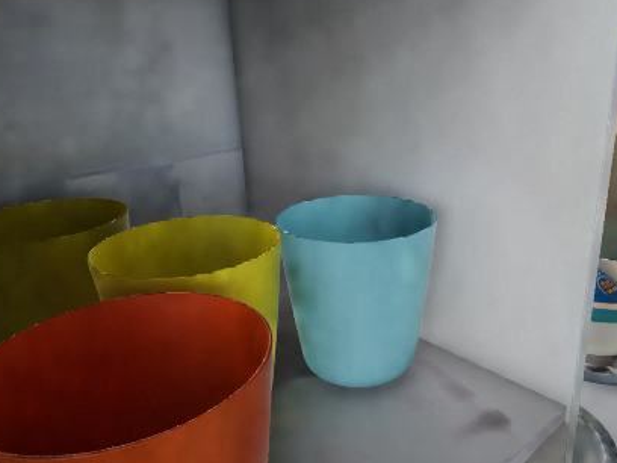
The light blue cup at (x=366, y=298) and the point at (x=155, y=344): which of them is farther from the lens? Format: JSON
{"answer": "light blue cup at (x=366, y=298)"}

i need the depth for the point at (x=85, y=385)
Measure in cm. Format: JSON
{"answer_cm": 18.3}

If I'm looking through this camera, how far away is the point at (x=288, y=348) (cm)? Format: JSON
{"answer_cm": 30.5}

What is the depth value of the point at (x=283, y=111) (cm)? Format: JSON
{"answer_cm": 35.9}

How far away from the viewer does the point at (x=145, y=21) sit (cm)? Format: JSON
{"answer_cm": 35.0}

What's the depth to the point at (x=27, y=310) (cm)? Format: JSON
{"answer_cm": 25.9}

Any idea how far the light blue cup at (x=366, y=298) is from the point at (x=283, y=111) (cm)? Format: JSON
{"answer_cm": 17.2}

